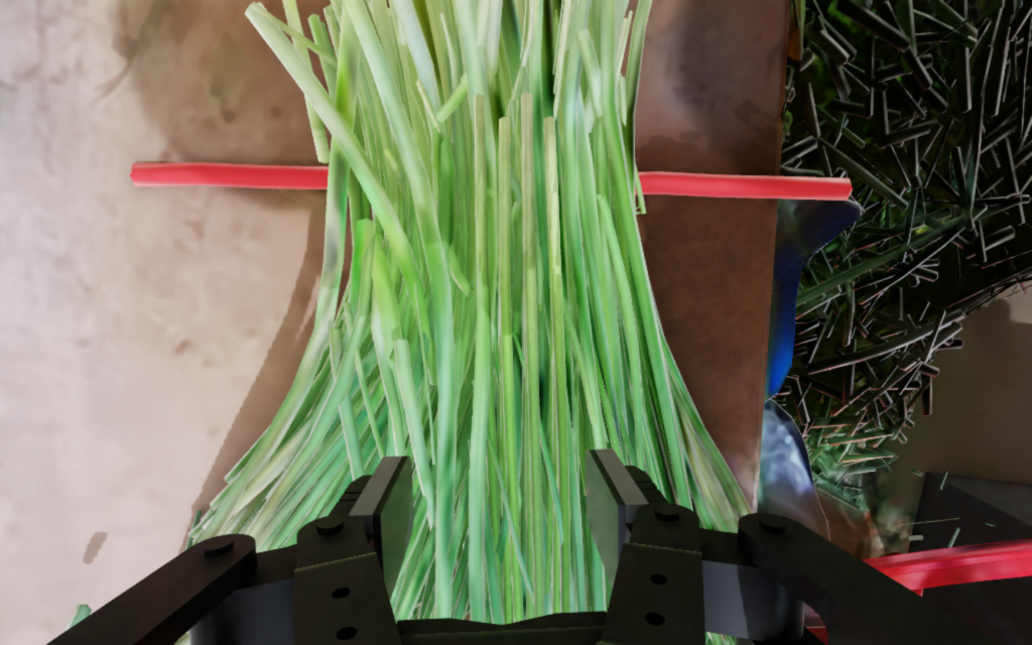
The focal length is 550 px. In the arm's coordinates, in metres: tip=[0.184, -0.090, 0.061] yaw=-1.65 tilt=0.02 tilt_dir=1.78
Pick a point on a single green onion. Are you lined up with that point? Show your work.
Single green onion: at (563, 575)
Going straight down, the gripper lands at: (501, 413)
Error right in the image ~ 0.025 m
Error up in the image ~ -0.071 m
Image right, in the arm's axes = (cos(yaw), sin(yaw)) = (cos(-1.65), sin(-1.65)) = (-0.079, -0.997)
Image up, in the arm's axes = (-sin(yaw), cos(yaw)) = (0.997, -0.079)
Move = error right * image right + error up * image up = 0.025 * (-0.079, -0.997) + (-0.071) * (0.997, -0.079) = (-0.073, -0.019) m
Goal = tip + move = (0.184, -0.090) + (-0.073, -0.019) = (0.111, -0.109) m
Distance to move = sqrt((-0.073)**2 + (-0.019)**2) = 0.075 m
Lined up (within 0.02 m)? 0.075 >= 0.02, so no
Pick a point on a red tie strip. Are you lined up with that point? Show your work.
Red tie strip: at (710, 183)
Going straight down, the gripper lands at: (501, 413)
Error right in the image ~ 0.106 m
Error up in the image ~ 0.097 m
Image right, in the arm's axes = (cos(yaw), sin(yaw)) = (cos(-1.65), sin(-1.65)) = (-0.079, -0.997)
Image up, in the arm's axes = (-sin(yaw), cos(yaw)) = (0.997, -0.079)
Move = error right * image right + error up * image up = 0.106 * (-0.079, -0.997) + 0.097 * (0.997, -0.079) = (0.088, -0.113) m
Goal = tip + move = (0.184, -0.090) + (0.088, -0.113) = (0.272, -0.203) m
Distance to move = sqrt(0.088**2 + (-0.113)**2) = 0.143 m
Lined up (within 0.02 m)? 0.143 >= 0.02, so no
